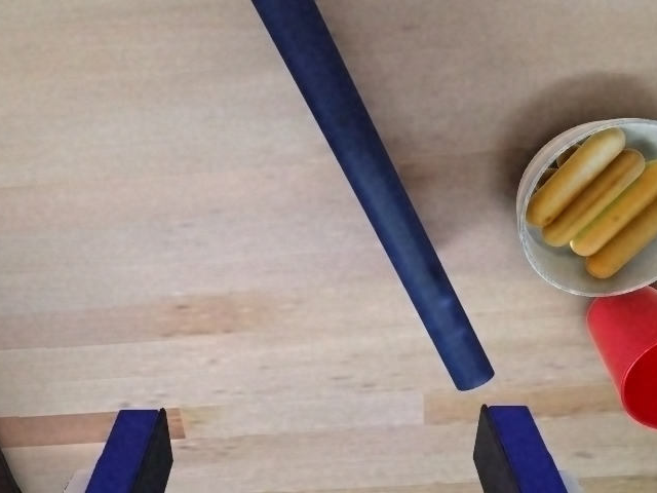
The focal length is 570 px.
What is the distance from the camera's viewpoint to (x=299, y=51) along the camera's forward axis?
21.2 cm

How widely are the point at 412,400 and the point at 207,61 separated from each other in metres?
0.301

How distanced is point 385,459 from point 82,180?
333 millimetres

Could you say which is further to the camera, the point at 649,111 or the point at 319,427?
the point at 319,427

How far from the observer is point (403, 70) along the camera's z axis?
356 millimetres

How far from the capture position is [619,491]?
19.91 inches

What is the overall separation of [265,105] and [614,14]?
218 millimetres

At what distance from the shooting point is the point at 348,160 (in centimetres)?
23.0

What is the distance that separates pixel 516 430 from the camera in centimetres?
13.6

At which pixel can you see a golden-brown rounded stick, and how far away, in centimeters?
(558, 228), 35.5 centimeters

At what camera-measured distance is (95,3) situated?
339 millimetres

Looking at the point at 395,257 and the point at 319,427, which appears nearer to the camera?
the point at 395,257

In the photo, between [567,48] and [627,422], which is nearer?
[567,48]

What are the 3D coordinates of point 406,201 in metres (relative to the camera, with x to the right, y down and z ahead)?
(0.032, -0.019, 0.239)

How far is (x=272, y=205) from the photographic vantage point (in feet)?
1.290

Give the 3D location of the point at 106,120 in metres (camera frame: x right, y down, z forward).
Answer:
(-0.146, -0.082, 0.368)

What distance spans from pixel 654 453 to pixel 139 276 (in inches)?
17.67

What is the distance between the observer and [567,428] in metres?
0.476
